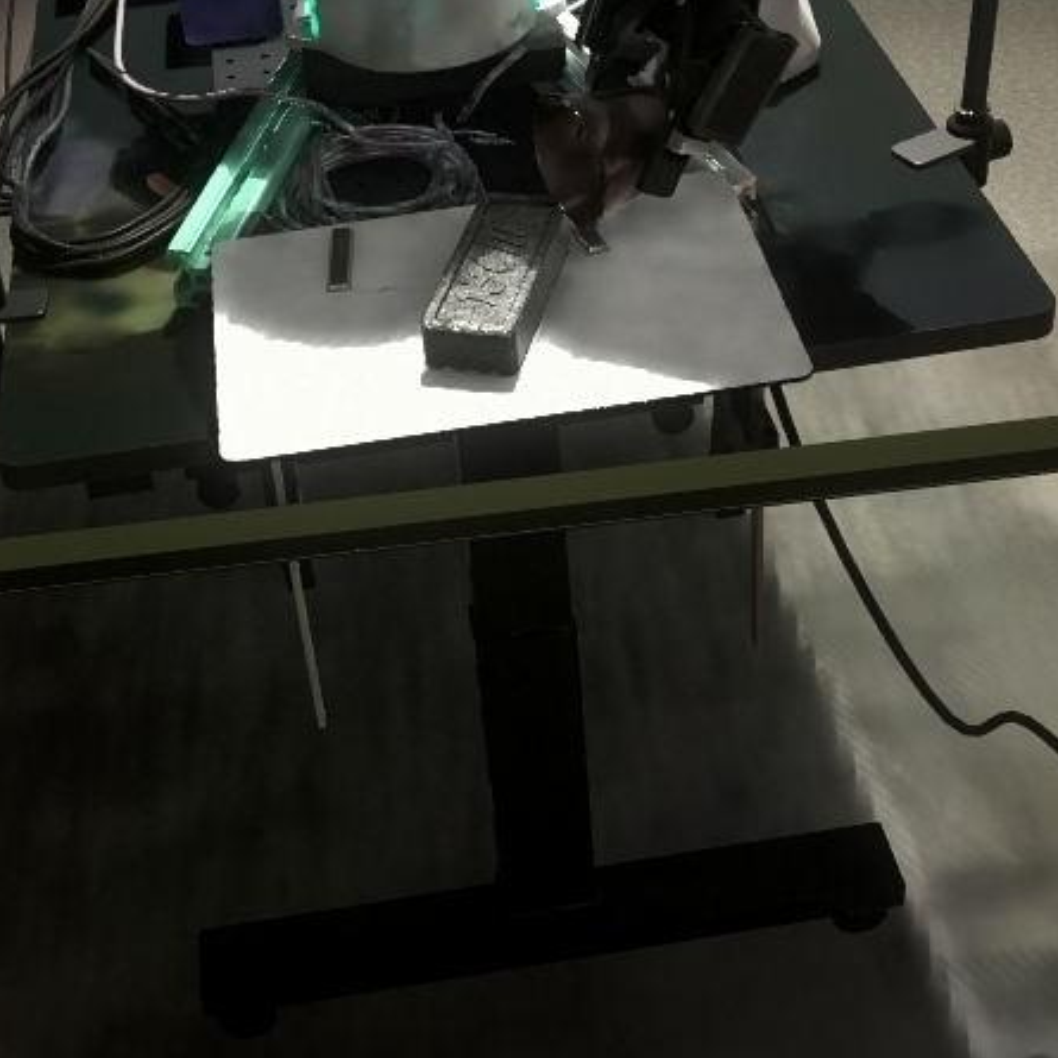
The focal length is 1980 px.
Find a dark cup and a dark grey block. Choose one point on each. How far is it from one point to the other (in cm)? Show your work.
Dark cup: at (590, 181), depth ≈ 105.9 cm
Dark grey block: at (498, 300), depth ≈ 101.2 cm
Gap across the image ≈ 8.3 cm
Depth gap = 105.9 − 101.2 = 4.7 cm
Straight-line distance = √(gap across the image² + depth gap²) = √(8.3² + 4.7²) = 9.5 cm
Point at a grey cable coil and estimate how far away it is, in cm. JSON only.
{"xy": [341, 153], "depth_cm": 127.0}
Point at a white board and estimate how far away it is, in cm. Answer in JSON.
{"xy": [310, 348], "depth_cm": 104.0}
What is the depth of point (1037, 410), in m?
2.234
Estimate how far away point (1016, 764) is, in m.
1.806
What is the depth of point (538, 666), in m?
1.434
